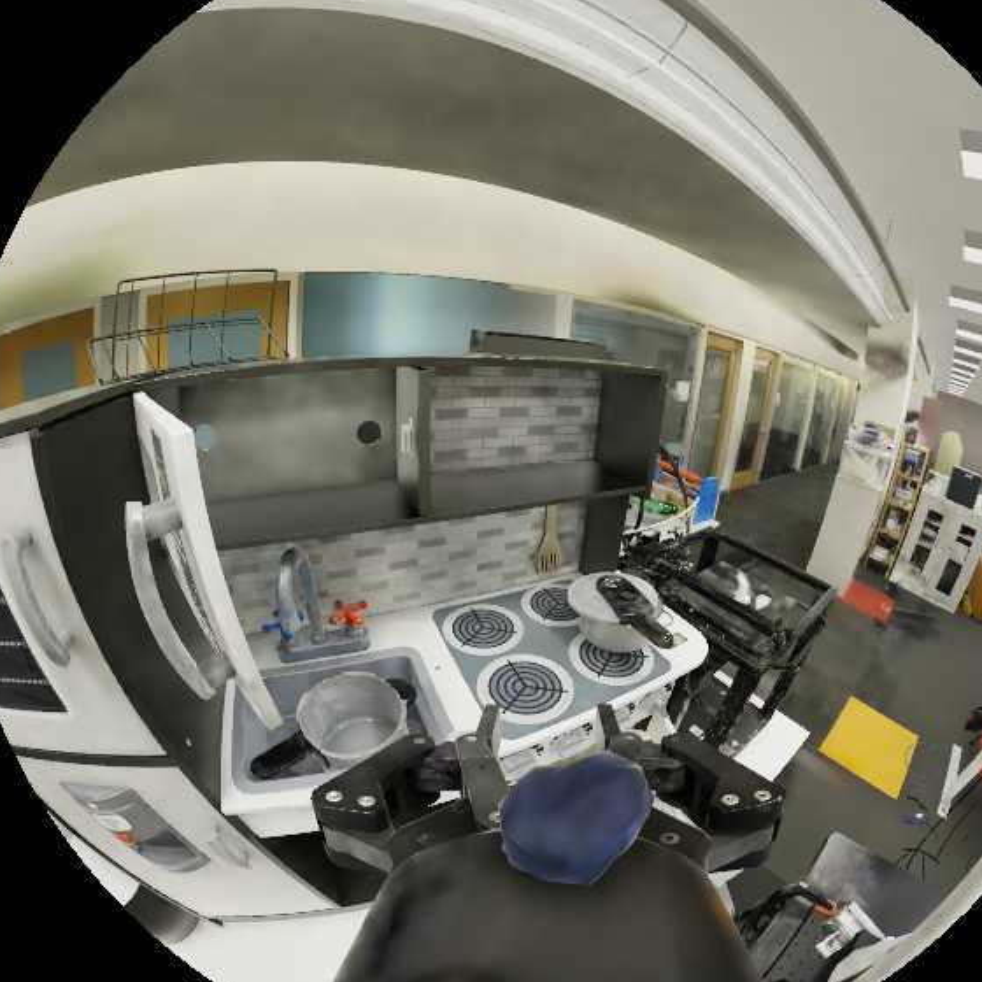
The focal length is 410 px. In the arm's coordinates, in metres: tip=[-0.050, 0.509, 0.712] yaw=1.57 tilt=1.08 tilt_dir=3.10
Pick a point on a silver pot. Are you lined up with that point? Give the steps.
Silver pot: at (626, 642)
Going straight down, the gripper lands at: (514, 929)
Error right in the image ≈ 0.122 m
Error up in the image ≈ 0.283 m
Image right, in the arm's axes = (cos(yaw), sin(yaw)) = (cos(1.57), sin(1.57)) = (0.001, 1.000)
Image up, in the arm's axes = (-sin(yaw), cos(yaw)) = (-1.000, 0.001)
Move = error right * image right + error up * image up = 0.122 * (0.001, 1.000) + 0.283 * (-1.000, 0.001) = (-0.283, 0.122) m
New position = tip + move = (-0.050, 0.509) + (-0.283, 0.122) = (-0.333, 0.631) m
Length of the move = sqrt((-0.283)^2 + 0.122^2) = 0.308 m
Lined up (within 0.02 m)? 0.308 >= 0.02, so no
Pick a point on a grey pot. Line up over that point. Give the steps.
Grey pot: at (355, 714)
Going straight down, the gripper lands at: (514, 929)
Error right in the image ≈ -0.229 m
Error up in the image ≈ 0.181 m
Image right, in the arm's axes = (cos(yaw), sin(yaw)) = (cos(1.57), sin(1.57)) = (0.001, 1.000)
Image up, in the arm's axes = (-sin(yaw), cos(yaw)) = (-1.000, 0.001)
Move = error right * image right + error up * image up = -0.229 * (0.001, 1.000) + 0.181 * (-1.000, 0.001) = (-0.181, -0.229) m
New position = tip + move = (-0.050, 0.509) + (-0.181, -0.229) = (-0.231, 0.280) m
Length of the move = sqrt((-0.181)^2 + (-0.229)^2) = 0.292 m
Lined up before the move (within 0.02 m)? 0.292 >= 0.02, so no
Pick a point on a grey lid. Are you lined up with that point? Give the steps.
Grey lid: at (612, 600)
Going straight down, the gripper lands at: (514, 929)
Error right in the image ≈ 0.097 m
Error up in the image ≈ 0.310 m
Image right, in the arm's axes = (cos(yaw), sin(yaw)) = (cos(1.57), sin(1.57)) = (0.001, 1.000)
Image up, in the arm's axes = (-sin(yaw), cos(yaw)) = (-1.000, 0.001)
Move = error right * image right + error up * image up = 0.097 * (0.001, 1.000) + 0.310 * (-1.000, 0.001) = (-0.310, 0.097) m
New position = tip + move = (-0.050, 0.509) + (-0.310, 0.097) = (-0.360, 0.606) m
Length of the move = sqrt((-0.310)^2 + 0.097^2) = 0.325 m
Lined up (within 0.02 m)? 0.325 >= 0.02, so no
